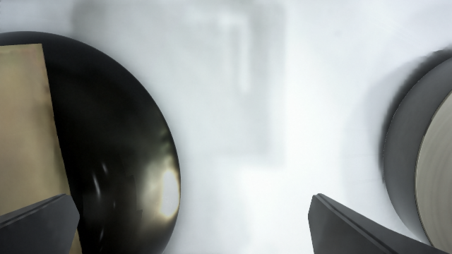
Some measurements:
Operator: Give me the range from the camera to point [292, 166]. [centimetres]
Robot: About 26.7cm from the camera.
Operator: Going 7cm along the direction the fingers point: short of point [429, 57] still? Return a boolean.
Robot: true
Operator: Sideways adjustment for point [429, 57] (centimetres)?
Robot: Probably 14.1cm right.
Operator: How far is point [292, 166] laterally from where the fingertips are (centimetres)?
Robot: I'd say 5.4cm right.
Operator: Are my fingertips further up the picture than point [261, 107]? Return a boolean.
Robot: False.
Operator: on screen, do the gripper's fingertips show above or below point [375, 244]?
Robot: In the image, the gripper's fingertips are above point [375, 244].
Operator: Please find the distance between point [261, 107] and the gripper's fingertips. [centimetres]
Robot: Around 15.2cm to point [261, 107].
